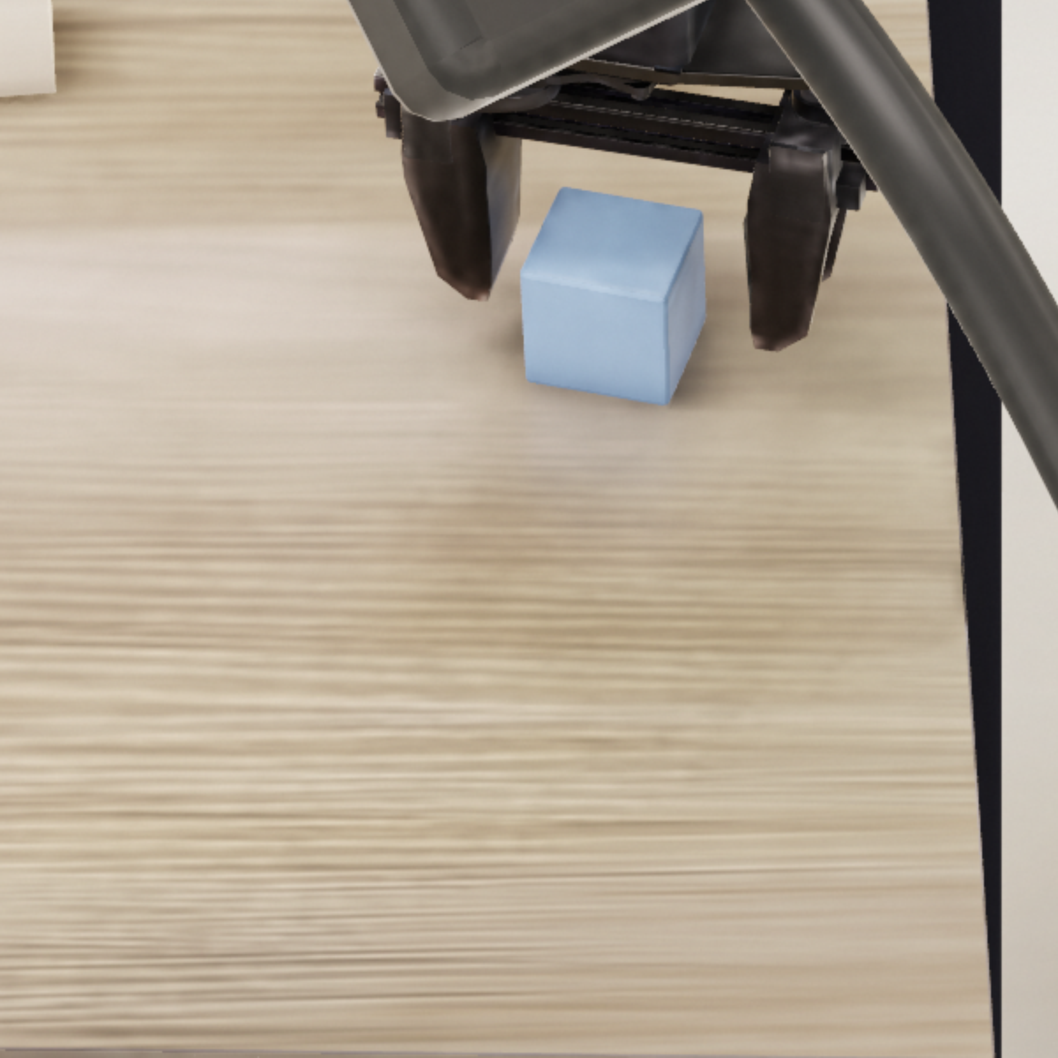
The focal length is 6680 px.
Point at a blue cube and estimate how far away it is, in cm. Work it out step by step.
Position in the image: (577, 304)
Edges: (596, 393), (629, 197)
Size in the image = sqrt((629 - 596)^2 + (393 - 197)^2) = 199 px
True size: about 3.9 cm
Distance = focal length * true size / size in the image = 6680 * 3.9 / 199 = 130.9 cm
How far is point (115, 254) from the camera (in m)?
1.341
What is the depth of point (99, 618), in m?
1.256
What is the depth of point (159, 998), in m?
1.177
